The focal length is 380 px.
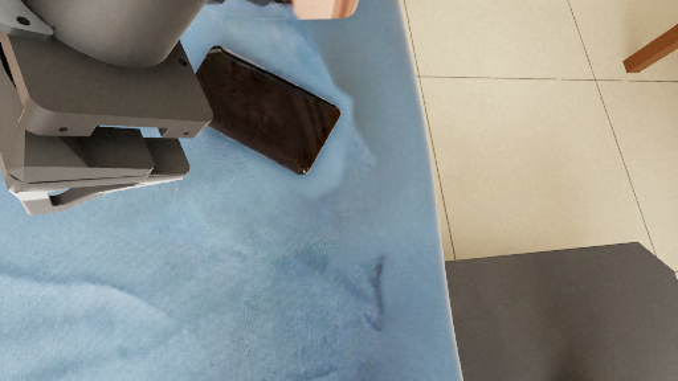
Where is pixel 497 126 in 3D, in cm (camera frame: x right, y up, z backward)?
(44.3, 18.0, -105.2)

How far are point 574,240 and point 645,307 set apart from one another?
0.327 meters

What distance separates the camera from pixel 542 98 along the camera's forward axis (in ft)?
3.661

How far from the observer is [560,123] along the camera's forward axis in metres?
1.102

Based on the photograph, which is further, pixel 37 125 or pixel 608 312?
pixel 608 312

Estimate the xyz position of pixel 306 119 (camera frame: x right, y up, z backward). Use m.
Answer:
(-0.033, 0.072, -0.380)

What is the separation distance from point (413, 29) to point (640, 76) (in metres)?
0.786

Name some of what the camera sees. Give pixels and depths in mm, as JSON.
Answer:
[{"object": "dark phone", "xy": [229, 86], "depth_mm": 374}]

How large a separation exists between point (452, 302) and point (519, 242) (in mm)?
445

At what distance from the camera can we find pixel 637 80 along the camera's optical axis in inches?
48.11

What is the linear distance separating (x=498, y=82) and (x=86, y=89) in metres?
1.155

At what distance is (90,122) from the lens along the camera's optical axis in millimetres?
124

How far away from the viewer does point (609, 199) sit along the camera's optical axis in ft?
3.466

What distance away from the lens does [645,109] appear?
1.190 meters

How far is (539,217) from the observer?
3.253 feet

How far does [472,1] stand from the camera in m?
1.175

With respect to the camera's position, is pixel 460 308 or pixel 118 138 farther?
pixel 460 308

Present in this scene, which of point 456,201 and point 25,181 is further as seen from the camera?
point 456,201
